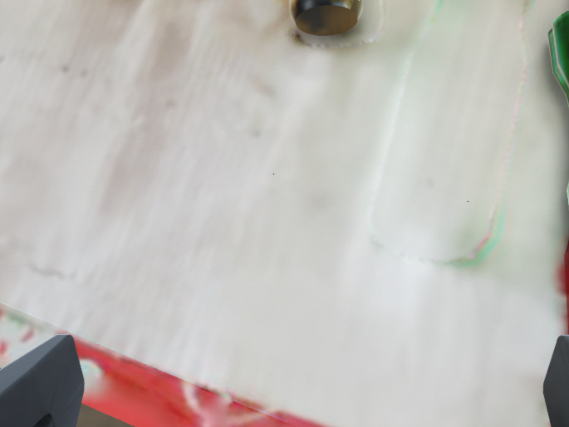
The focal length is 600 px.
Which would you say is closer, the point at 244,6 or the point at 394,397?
the point at 394,397

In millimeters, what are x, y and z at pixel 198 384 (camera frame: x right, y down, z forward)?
(-25, 49, 169)

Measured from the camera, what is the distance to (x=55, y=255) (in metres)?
0.176

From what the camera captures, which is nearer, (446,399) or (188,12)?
(446,399)

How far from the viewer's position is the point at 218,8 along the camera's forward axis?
18.8cm

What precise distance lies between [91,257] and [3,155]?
4.2cm

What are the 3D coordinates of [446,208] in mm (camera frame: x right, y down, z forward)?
(47, -1, 176)

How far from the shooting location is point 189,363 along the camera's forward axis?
17.0 cm

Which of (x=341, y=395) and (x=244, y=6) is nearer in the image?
(x=341, y=395)

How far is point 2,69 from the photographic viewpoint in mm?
186

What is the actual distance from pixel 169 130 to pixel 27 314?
2.67 inches

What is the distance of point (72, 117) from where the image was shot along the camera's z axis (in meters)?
0.183

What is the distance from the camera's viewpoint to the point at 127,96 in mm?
184

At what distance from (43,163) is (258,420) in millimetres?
99

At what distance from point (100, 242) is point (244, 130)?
54mm

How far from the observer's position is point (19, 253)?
0.579ft

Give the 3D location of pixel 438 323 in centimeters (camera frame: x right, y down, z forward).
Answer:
(4.3, 3.1, 17.0)

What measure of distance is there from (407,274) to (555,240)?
1.71 inches

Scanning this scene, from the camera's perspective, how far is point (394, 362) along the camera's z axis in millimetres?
169

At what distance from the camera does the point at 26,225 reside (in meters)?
0.178

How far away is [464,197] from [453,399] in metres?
0.057
